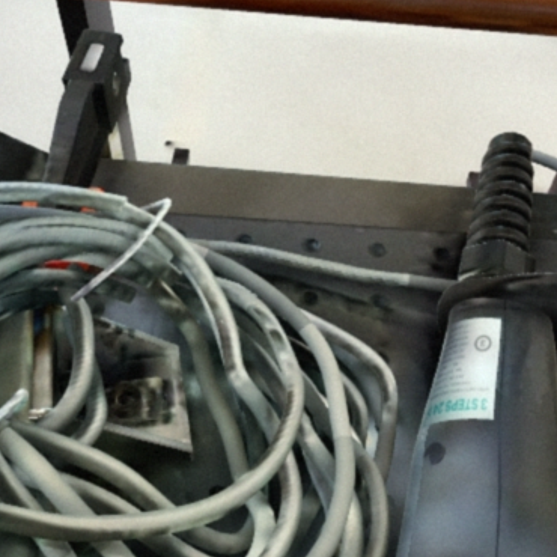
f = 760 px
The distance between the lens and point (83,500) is 0.178 meters.
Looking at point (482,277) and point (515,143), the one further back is point (515,143).
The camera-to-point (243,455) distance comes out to 0.223 meters.
